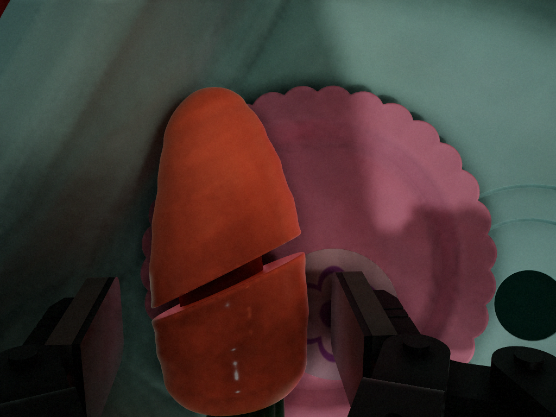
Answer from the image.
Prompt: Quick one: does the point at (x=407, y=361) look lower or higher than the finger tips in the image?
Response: lower

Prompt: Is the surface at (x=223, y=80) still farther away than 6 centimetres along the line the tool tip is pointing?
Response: no

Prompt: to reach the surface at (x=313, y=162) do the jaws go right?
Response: yes

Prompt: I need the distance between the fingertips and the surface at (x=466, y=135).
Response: 7.7 centimetres

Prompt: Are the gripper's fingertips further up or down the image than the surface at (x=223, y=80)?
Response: down

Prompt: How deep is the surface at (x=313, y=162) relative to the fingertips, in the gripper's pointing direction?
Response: 2.2 centimetres

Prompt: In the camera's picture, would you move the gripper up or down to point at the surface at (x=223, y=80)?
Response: up

